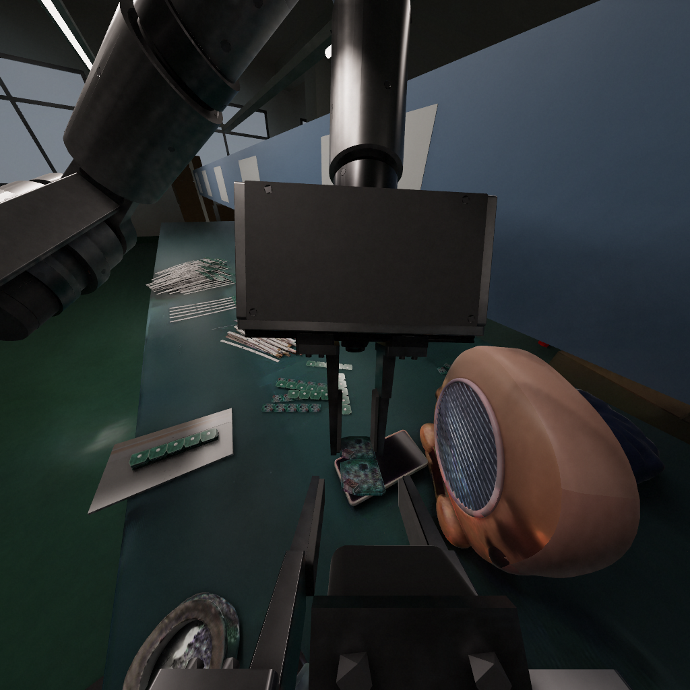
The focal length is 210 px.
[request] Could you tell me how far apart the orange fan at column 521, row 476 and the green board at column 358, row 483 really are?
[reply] approx. 21cm
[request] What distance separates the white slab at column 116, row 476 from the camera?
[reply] approx. 39cm
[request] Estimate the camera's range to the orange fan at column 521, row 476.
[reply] approx. 22cm
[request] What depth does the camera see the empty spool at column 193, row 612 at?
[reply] approx. 25cm
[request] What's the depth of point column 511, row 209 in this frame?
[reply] approx. 23cm
